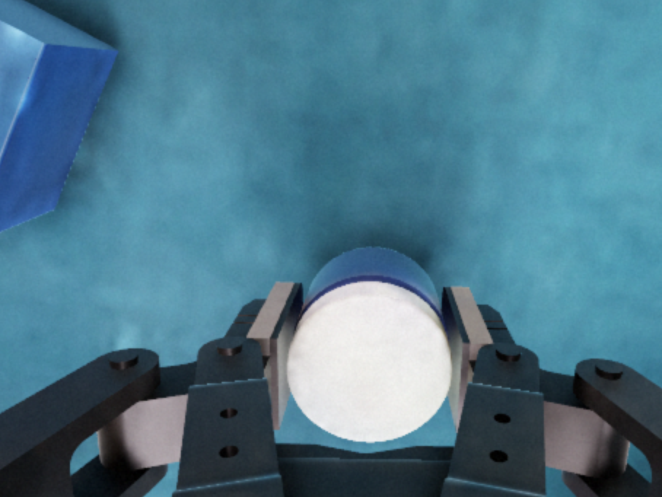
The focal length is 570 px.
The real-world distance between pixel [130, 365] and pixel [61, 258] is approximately 3.5 inches.
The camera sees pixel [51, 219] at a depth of 7.1 inches.
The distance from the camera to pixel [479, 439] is 3.1 inches.
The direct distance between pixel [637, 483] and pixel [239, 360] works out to 3.1 inches.
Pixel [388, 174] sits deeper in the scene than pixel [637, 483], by 2.5 inches.
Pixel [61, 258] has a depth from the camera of 7.2 inches.
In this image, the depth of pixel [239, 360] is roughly 4.4 inches.
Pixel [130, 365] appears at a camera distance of 4.3 inches.
